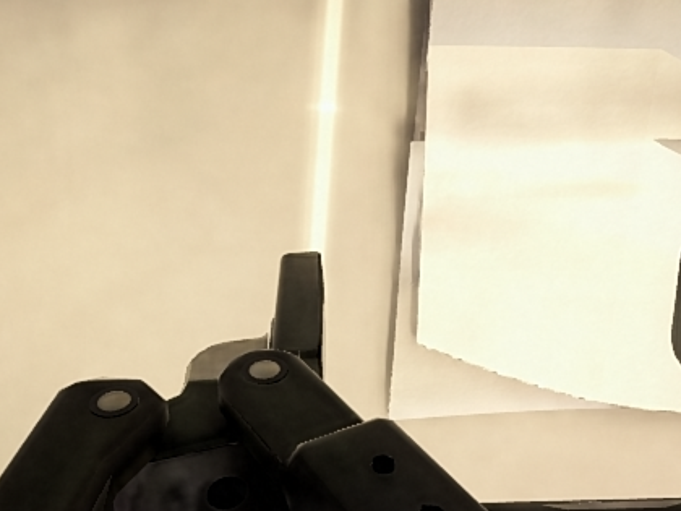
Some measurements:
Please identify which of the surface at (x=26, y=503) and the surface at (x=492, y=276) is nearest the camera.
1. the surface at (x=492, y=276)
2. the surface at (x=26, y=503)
2
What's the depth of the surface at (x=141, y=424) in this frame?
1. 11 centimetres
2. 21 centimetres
1
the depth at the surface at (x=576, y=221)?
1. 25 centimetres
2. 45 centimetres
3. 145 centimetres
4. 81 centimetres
1
